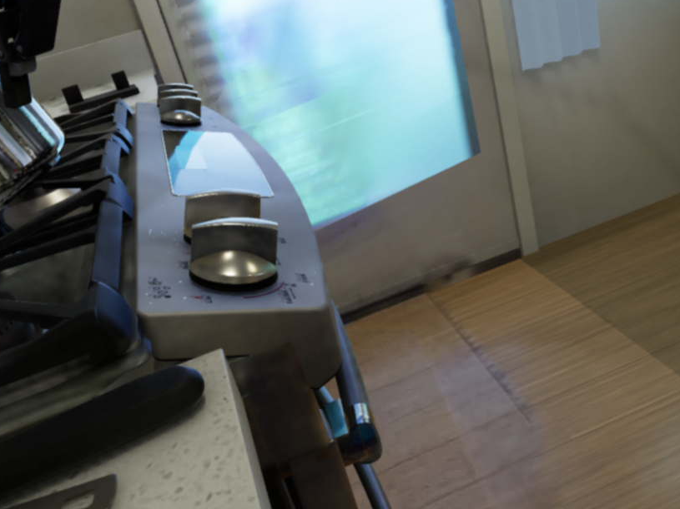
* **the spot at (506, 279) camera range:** 2.07 m
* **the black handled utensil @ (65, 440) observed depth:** 0.30 m
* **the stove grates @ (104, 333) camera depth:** 0.34 m
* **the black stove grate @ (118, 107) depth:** 0.94 m
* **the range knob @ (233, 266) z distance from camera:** 0.39 m
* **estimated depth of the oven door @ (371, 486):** 0.85 m
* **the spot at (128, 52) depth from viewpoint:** 1.62 m
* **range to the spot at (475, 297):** 2.02 m
